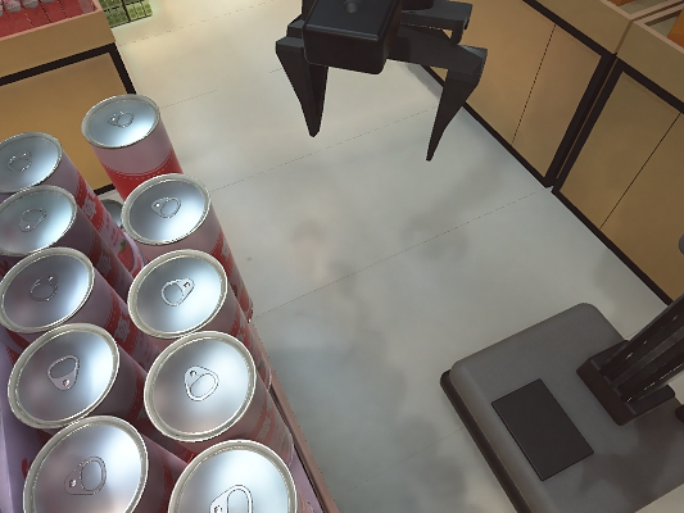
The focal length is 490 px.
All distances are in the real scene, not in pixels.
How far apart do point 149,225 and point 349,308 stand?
1.213 meters

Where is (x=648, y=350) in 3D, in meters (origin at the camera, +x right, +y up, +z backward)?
(0.633, -0.195, -1.026)

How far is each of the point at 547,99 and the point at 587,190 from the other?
343 millimetres

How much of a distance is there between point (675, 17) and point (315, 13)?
154.4cm

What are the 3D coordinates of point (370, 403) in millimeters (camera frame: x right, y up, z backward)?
(82, -430, -1427)

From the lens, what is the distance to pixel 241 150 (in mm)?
2030

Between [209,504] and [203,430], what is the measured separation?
4.7 cm

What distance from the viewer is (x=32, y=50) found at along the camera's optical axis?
1.392m

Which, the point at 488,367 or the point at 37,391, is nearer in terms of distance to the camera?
the point at 37,391

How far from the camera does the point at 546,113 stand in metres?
1.729

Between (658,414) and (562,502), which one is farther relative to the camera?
(658,414)

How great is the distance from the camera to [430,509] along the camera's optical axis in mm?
1269

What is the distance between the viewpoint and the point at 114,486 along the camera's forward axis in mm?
308

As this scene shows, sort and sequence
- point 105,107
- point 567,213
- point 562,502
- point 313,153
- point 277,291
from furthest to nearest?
point 313,153, point 567,213, point 277,291, point 562,502, point 105,107

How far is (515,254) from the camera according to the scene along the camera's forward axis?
1.713 meters

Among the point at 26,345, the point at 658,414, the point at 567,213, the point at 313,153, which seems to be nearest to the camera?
the point at 26,345

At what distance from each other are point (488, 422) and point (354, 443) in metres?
0.377

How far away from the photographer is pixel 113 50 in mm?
1511

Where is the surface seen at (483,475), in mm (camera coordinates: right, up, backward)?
(377, -586, -1315)

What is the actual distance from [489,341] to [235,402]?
131.9 centimetres

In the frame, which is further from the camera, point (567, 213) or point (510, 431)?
point (567, 213)

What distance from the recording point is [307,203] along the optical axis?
1.861 m

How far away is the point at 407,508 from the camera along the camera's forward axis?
50.06 inches
